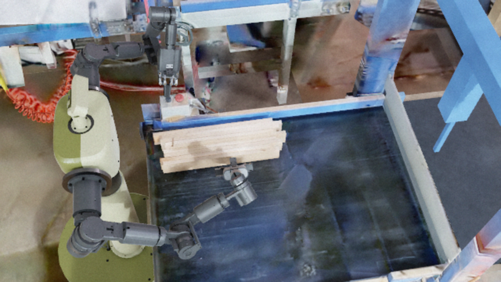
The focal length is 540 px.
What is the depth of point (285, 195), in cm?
226.6
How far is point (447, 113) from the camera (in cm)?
188.7
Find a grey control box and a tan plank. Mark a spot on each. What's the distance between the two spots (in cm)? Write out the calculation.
Grey control box: at (176, 114), depth ≈ 240.2 cm
Tan plank: at (250, 157), depth ≈ 232.1 cm
Offset in the image plane ≈ 37.7 cm
Depth offset = 240.2 − 232.1 = 8.1 cm
Straight-line distance = √(offset in the image plane² + depth offset²) = √(37.7² + 8.1²) = 38.6 cm
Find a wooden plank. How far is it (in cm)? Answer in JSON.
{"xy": [183, 156], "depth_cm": 228.4}
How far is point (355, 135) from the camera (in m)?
2.44
